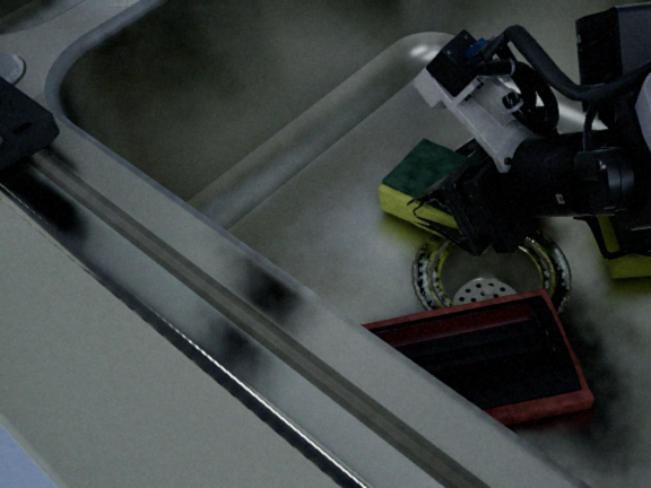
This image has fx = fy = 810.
closer one (pixel (436, 409), pixel (408, 8)):
pixel (436, 409)
camera proximity pixel (573, 271) vs pixel (315, 308):
pixel (315, 308)
nearest pick (pixel (459, 221), pixel (27, 92)):
pixel (27, 92)
range to pixel (401, 247):
0.633 meters
